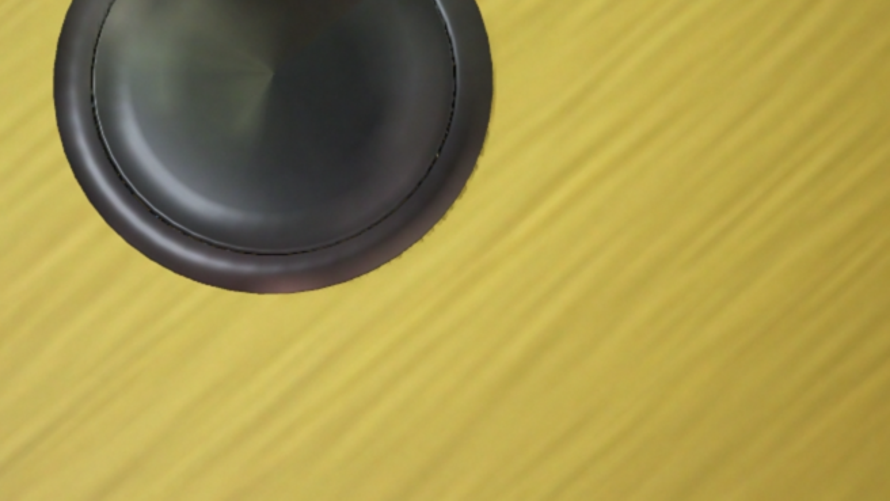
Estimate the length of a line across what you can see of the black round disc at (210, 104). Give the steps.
Real size ≈ 6.0 cm
Edge pixels: (54, 104), (490, 104)
Size in pixels = 490 − 54 = 436 px
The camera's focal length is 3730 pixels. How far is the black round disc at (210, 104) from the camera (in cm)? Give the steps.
Depth = focal length × real size ÷ size in pixels = 3730 × 6.0 ÷ 436 = 51.3 cm
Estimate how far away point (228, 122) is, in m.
0.509
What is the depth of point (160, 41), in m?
0.513
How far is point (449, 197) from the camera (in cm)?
51.0
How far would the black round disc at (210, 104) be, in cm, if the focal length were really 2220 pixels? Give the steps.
Depth = focal length × real size ÷ size in pixels = 2220 × 6.0 ÷ 436 = 30.6 cm
